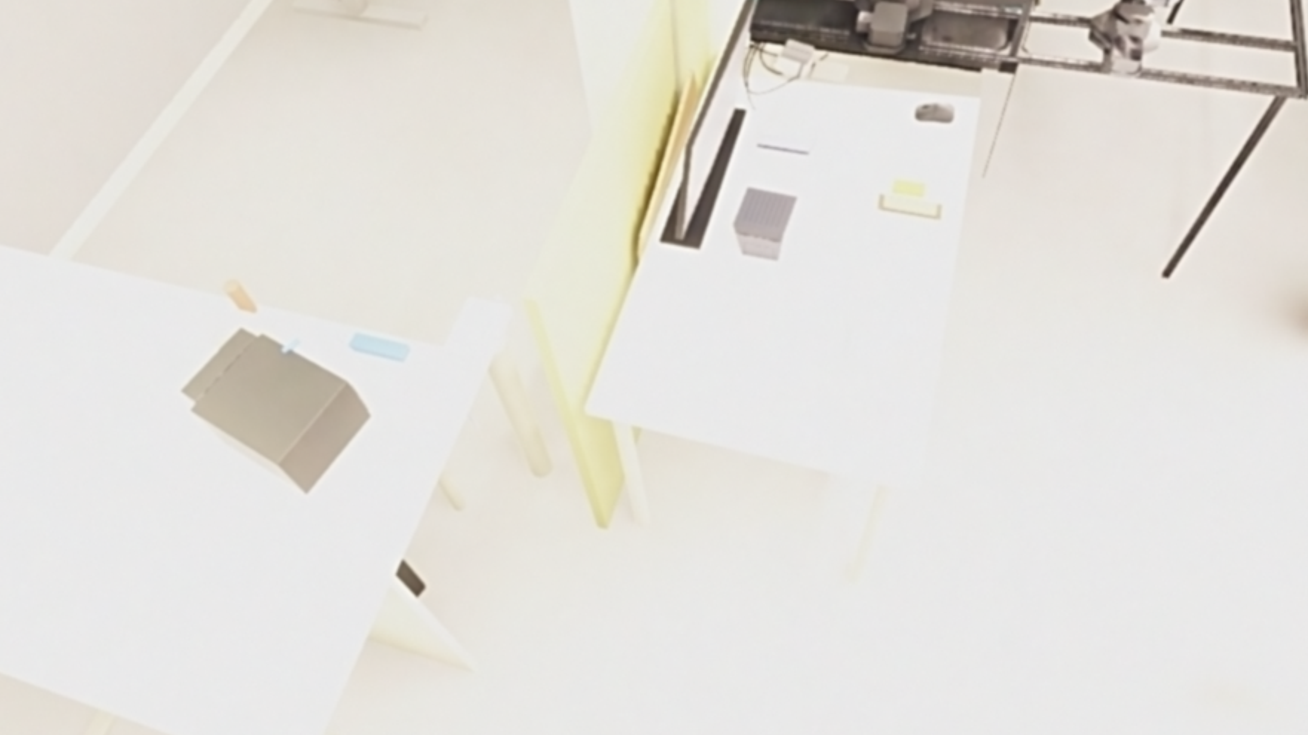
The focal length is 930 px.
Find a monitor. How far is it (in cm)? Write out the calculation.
Location: (702, 149)
Opposite edges: (676, 246), (749, 29)
Span in the image = √((749 - 676)² + (246 - 29)²) = 229 px
True span ≈ 52.7 cm
Distance from the camera = focal length × true span / span in the image = 930 × 52.7 / 229 = 214.0 cm
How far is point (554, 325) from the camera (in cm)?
174.2
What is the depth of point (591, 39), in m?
2.639
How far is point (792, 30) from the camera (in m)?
2.475
